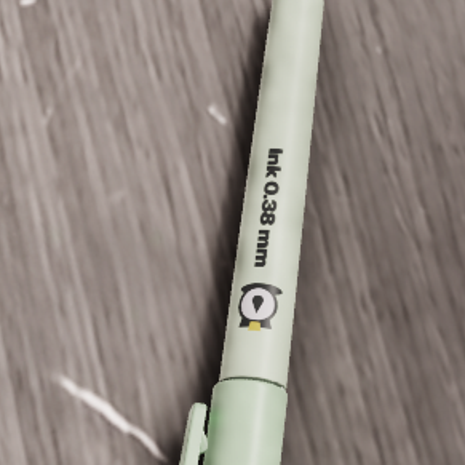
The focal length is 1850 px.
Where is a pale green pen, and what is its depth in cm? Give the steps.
Pixel: (258, 313)
Endpoints: (246, 180), (305, 188)
Apparent size = √((305 - 246)² + (188 - 180)²) = 60 px
Physical size ≈ 1.1 cm
Distance = focal length × physical size / apparent size = 1850 × 1.1 / 60 = 33.9 cm
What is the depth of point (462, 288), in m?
0.347
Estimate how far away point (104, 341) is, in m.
0.332
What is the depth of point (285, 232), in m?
0.334
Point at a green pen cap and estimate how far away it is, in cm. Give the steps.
Pixel: (259, 401)
Endpoints: (187, 421), (284, 421)
Apparent size = 284 - 187 = 97 px
Physical size ≈ 1.7 cm
Distance = focal length × physical size / apparent size = 1850 × 1.7 / 97 = 32.4 cm
